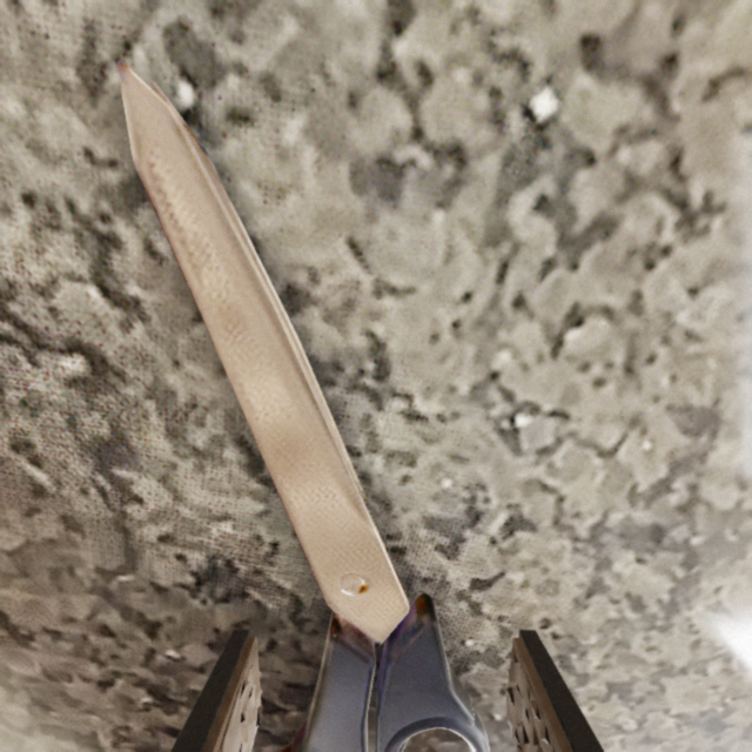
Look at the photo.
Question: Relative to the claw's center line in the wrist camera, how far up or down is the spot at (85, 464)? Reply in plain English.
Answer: 5.5 centimetres up.

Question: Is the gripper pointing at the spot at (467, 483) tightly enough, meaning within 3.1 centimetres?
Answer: nope

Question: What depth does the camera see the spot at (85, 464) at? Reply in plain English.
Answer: 8.7 centimetres from the camera.

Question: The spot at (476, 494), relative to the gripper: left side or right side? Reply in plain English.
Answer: Looks like right.

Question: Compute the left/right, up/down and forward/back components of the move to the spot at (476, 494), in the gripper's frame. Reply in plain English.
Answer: The gripper should go 2.3 centimetres right, 4.7 centimetres up and 0.7 centimetres forward.

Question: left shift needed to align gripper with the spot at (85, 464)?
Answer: yep

